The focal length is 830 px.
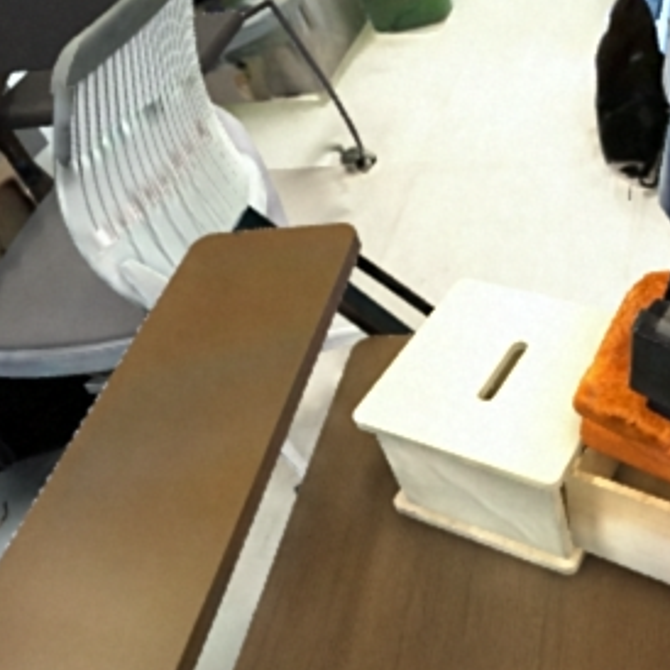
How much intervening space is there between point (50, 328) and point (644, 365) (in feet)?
3.950

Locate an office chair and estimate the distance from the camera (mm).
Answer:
(89, 287), 1446 mm

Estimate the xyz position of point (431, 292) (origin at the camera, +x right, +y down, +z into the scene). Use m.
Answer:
(0.231, -0.096, 1.925)

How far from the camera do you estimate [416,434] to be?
20.44 inches

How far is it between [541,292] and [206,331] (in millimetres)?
1295

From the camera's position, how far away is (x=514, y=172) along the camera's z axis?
7.164ft

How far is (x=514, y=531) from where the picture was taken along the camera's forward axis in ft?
1.779

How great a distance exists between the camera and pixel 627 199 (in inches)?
77.19

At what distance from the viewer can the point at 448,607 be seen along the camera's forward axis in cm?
54.5

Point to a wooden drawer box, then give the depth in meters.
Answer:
(502, 392), 0.521 meters

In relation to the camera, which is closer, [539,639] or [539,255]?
[539,639]

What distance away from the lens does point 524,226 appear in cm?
200.3

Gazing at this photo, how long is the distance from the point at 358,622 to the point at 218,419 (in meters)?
0.166

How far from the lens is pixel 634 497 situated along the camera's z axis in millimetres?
450

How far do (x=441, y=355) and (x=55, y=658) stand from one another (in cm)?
28.7

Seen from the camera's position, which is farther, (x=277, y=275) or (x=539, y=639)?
(x=277, y=275)

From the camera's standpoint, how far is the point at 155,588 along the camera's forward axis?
1.576 ft

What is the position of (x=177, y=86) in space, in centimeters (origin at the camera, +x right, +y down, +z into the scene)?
(-20.5, -34.1, 126.1)
